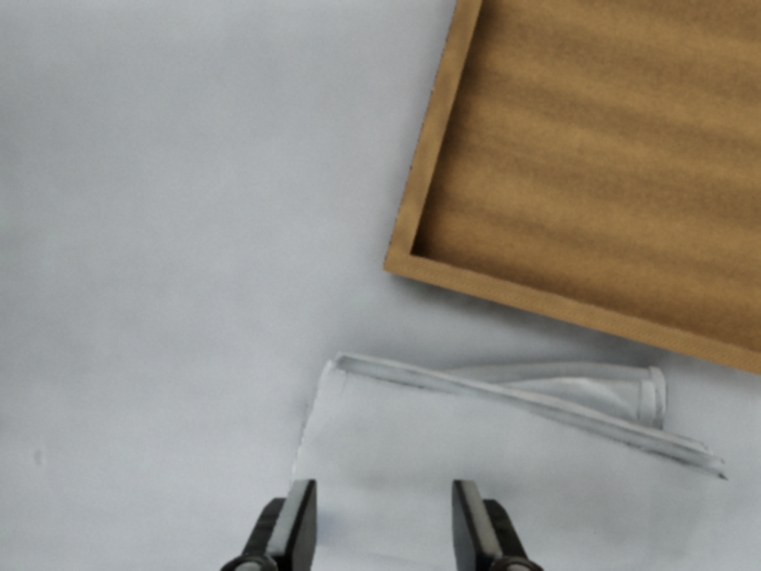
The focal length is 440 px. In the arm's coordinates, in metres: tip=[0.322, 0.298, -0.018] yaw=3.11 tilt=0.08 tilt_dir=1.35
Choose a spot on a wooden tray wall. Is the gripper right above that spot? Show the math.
Wooden tray wall: at (439, 106)
Spot straight below the gripper: (384, 469)
Error right in the image ≈ 0.020 m
Error up in the image ≈ 0.131 m
Image right, in the arm's axes = (cos(yaw), sin(yaw)) = (cos(3.11), sin(3.11)) = (-1.000, 0.032)
Image up, in the arm's axes = (-sin(yaw), cos(yaw)) = (-0.032, -1.000)
Move = error right * image right + error up * image up = 0.020 * (-1.000, 0.032) + 0.131 * (-0.032, -1.000) = (-0.024, -0.130) m
New position = tip + move = (0.322, 0.298) + (-0.024, -0.130) = (0.298, 0.168) m
Length of the move = sqrt((-0.024)^2 + (-0.130)^2) = 0.132 m
Lined up (within 0.02 m)? 0.132 >= 0.02, so no
